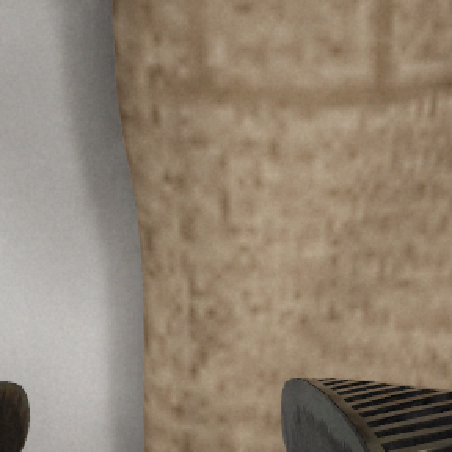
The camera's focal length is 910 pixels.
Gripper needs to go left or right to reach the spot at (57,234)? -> left
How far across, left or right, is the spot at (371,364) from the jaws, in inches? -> 1.4in right
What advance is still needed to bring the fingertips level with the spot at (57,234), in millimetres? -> 16mm
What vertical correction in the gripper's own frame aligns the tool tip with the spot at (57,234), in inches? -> 0.7in up
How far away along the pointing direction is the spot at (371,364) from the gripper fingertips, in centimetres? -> 0.9cm
